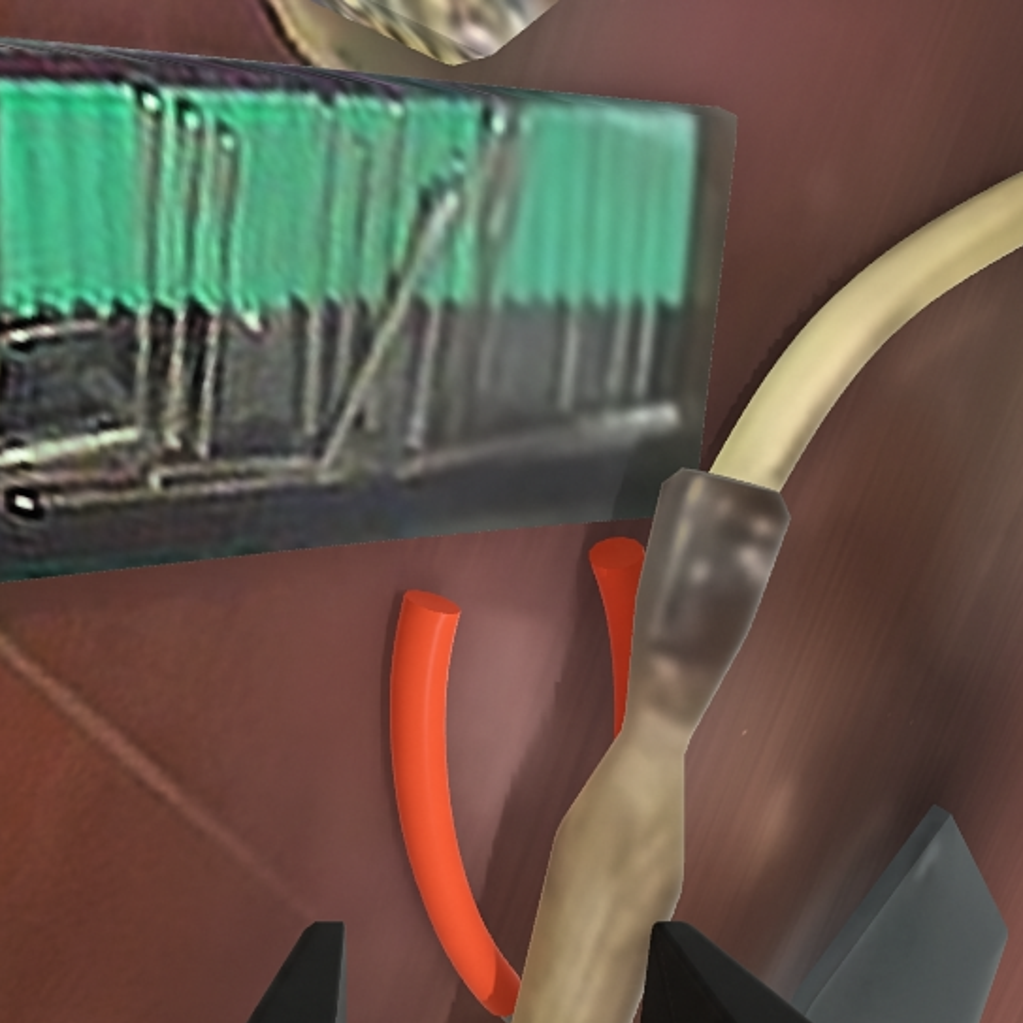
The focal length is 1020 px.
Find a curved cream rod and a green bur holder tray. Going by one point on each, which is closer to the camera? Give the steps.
Curved cream rod: at (837, 349), depth: about 16.9 cm
Green bur holder tray: at (164, 300), depth: about 12.9 cm
Depths: 12.9 < 16.9
Answer: green bur holder tray
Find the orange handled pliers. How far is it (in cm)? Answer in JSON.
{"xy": [415, 711], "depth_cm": 15.8}
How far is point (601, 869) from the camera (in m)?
0.158
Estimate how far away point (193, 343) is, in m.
0.132
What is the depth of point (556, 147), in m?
0.144
